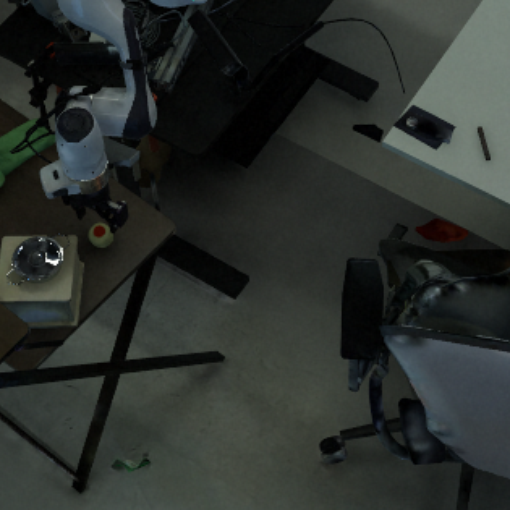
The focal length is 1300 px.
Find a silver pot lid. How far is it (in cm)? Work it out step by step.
Pixel: (47, 258)
Edges: (11, 258), (62, 258)
Apparent span = 62 - 11 = 51 px
Actual span ≈ 9.9 cm
Distance from the camera = focal length * actual span / apparent span = 1300 * 9.9 / 51 = 252.4 cm
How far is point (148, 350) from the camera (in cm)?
337.9
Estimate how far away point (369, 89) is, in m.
3.79
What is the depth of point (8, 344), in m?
2.45
